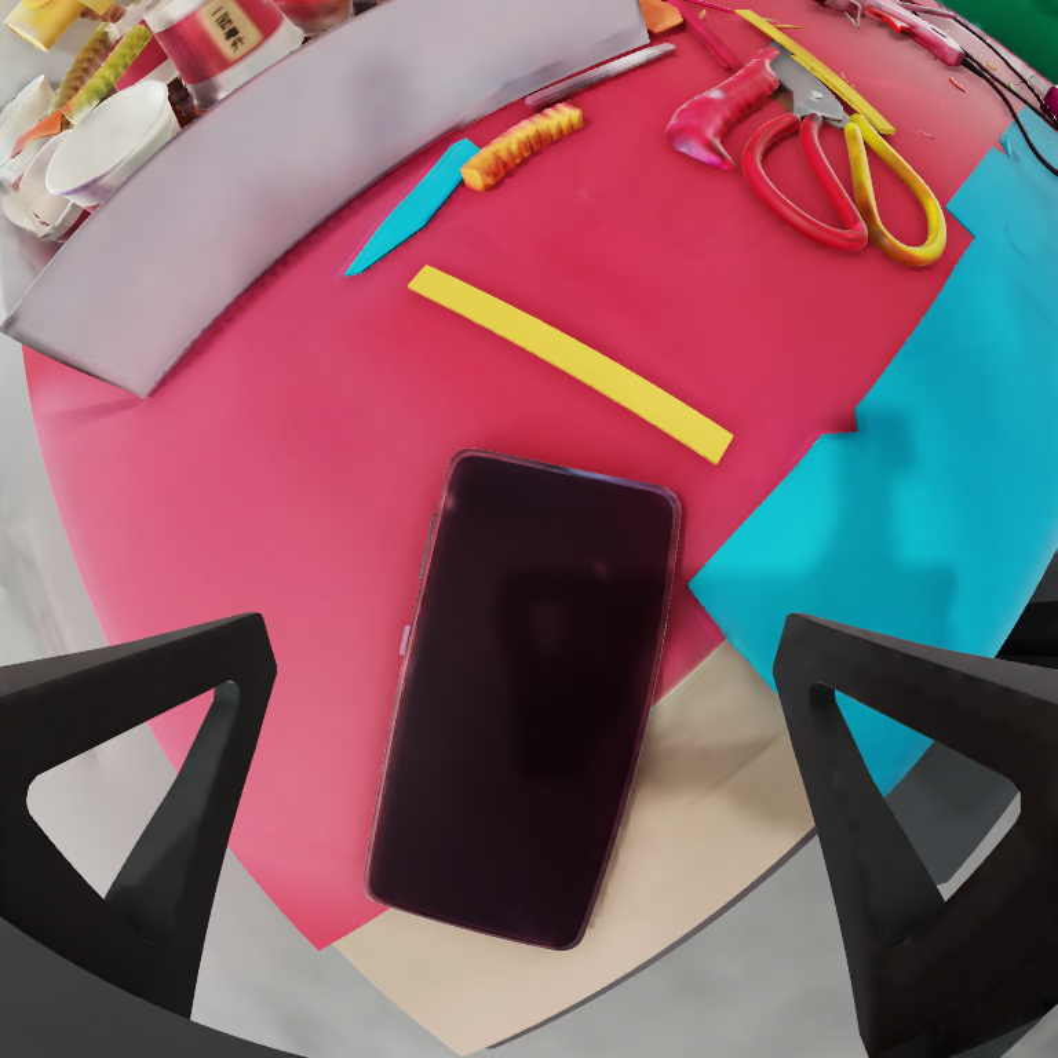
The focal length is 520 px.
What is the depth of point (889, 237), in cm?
17.3
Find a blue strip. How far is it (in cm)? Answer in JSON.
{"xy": [445, 172], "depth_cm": 20.6}
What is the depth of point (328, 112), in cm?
16.4
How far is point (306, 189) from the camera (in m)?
0.188
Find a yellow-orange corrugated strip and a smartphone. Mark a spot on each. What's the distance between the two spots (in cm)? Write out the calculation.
Yellow-orange corrugated strip: at (528, 135), depth ≈ 19.5 cm
Smartphone: at (566, 547), depth ≈ 16.5 cm
Offset across the image ≈ 18.8 cm
Depth offset = 19.5 - 16.5 = 3.0 cm
Distance = sqrt(offset across the image^2 + depth offset^2) = sqrt(18.8^2 + 3.0^2) = 19.0 cm
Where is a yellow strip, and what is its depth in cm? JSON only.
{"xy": [645, 404], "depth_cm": 17.7}
